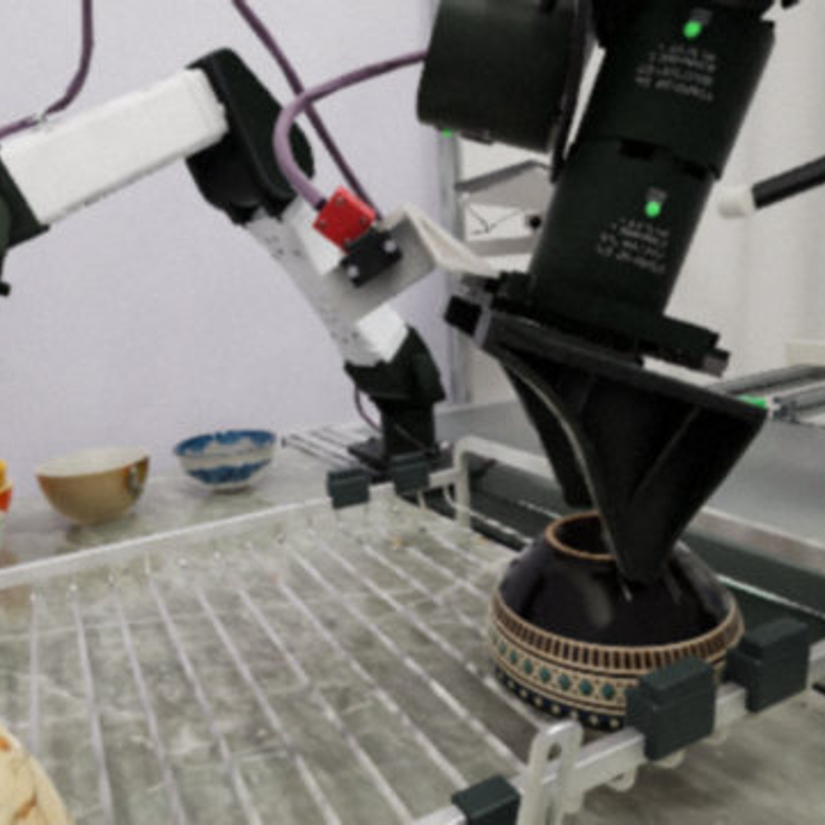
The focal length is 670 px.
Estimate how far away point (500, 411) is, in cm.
107.3
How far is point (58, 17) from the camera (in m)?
0.814
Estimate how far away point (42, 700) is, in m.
0.393
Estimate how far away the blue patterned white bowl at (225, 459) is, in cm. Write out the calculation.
Physical span ≈ 10.0 cm
Opposite edges: (179, 462), (270, 462)
Span in the image = 270 - 179 = 91 px
Distance from the camera = focal length · physical span / span in the image = 670 · 10.0 / 91 = 73.6 cm
